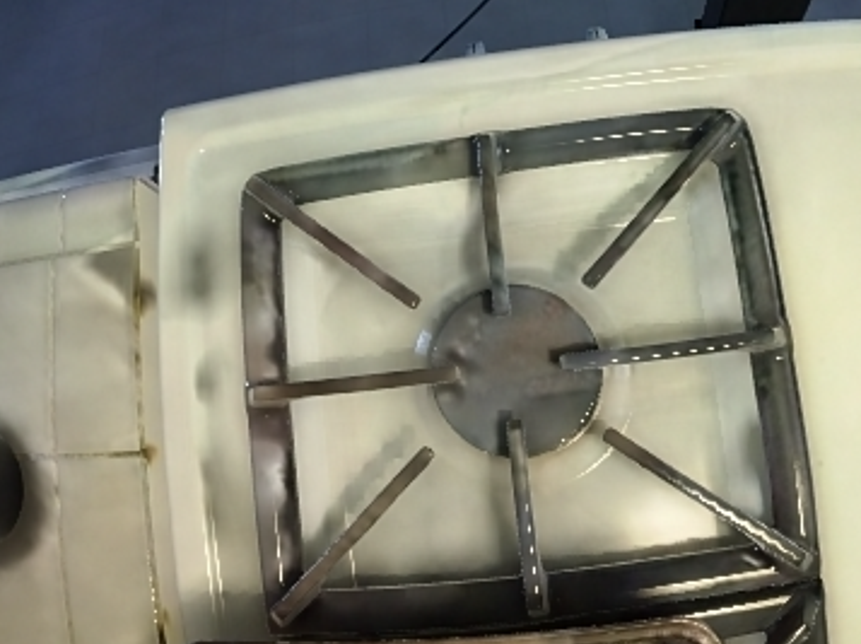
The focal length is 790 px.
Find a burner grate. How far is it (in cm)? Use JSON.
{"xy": [264, 411], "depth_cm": 35.6}
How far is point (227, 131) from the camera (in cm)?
39.5
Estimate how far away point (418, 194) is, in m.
0.385
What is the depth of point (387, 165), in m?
0.379
